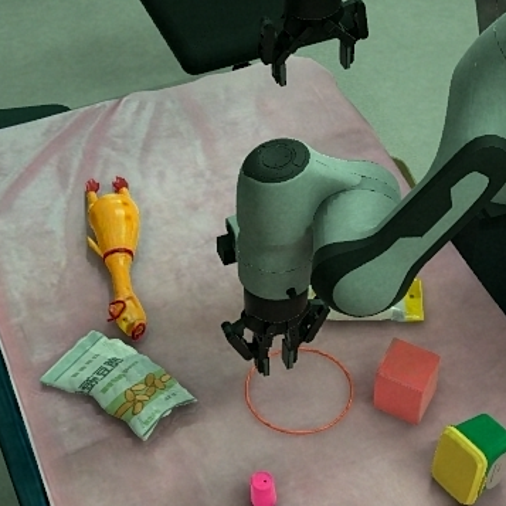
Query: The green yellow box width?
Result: about 11 cm
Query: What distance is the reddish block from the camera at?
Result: about 160 cm
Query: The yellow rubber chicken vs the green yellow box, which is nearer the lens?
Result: the green yellow box
